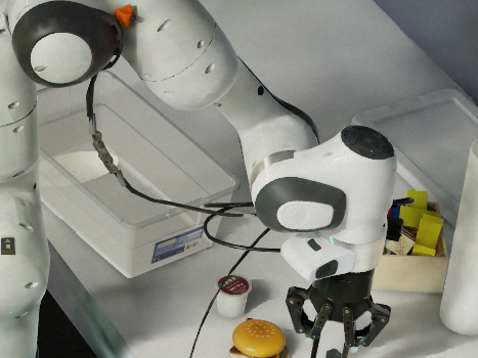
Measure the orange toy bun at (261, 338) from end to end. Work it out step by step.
True size ≈ 7.0 cm
Edge pixels: (232, 338), (285, 338)
Size in the image = 285 - 232 = 53 px
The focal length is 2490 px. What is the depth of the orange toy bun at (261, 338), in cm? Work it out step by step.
Distance from the camera = focal length * true size / size in the image = 2490 * 7.0 / 53 = 328.9 cm
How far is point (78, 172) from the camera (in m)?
3.587
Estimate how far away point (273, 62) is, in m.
3.874
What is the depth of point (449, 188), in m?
3.653
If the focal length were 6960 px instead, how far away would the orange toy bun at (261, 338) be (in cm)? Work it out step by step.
Distance from the camera = focal length * true size / size in the image = 6960 * 7.0 / 53 = 919.2 cm
